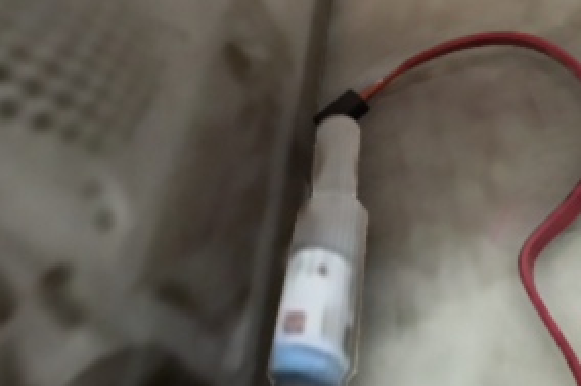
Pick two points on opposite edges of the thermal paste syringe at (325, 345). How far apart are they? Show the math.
Physical span ≈ 2.4 cm
Edge pixels: (272, 339), (357, 349)
Span in the image = √((357 - 272)² + (349 - 339)²) = 86 px
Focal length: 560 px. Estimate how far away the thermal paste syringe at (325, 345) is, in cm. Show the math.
Depth = focal length · physical span / span in the image = 560 · 2.4 / 86 = 15.6 cm
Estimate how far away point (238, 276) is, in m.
0.169
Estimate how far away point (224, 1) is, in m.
0.207
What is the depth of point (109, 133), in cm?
13.7
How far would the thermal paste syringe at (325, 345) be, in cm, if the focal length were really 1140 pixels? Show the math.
Depth = focal length · physical span / span in the image = 1140 · 2.4 / 86 = 31.8 cm
